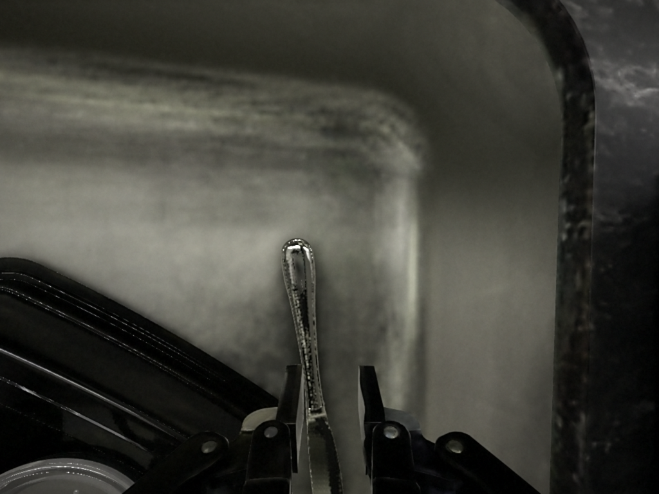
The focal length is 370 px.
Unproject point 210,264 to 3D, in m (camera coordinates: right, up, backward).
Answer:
(-0.074, -0.011, -0.229)

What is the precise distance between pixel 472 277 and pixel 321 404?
4.86 inches

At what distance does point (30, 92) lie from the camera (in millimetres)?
204

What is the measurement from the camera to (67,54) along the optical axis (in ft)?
0.624

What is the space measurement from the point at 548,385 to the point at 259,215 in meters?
0.175

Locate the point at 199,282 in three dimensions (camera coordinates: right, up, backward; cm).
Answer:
(-8.0, -2.2, -22.8)

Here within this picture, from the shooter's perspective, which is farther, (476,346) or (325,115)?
(325,115)

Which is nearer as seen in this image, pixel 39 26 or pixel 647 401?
pixel 647 401

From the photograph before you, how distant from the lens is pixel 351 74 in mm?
203

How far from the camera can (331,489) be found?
0.236m

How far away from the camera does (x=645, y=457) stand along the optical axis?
0.114 metres

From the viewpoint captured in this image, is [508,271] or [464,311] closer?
[508,271]

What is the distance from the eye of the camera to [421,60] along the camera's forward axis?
0.174 metres

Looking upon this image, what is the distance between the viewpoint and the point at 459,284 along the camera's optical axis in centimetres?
19.6

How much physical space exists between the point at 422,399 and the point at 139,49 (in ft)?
0.833

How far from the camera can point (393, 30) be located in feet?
0.516

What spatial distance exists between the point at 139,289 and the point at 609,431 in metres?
0.230
